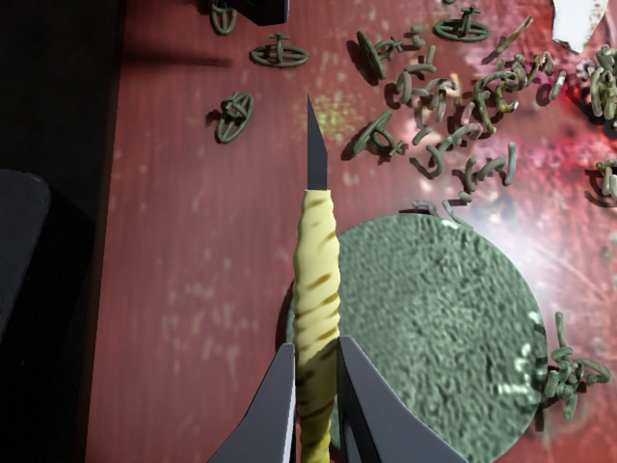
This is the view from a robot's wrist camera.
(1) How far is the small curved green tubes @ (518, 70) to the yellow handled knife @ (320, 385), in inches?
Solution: 7.2
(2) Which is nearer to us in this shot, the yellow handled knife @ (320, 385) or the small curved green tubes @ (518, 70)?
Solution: yellow handled knife
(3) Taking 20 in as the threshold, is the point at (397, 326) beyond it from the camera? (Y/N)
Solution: N.
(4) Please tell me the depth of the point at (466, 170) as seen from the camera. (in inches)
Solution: 9.1
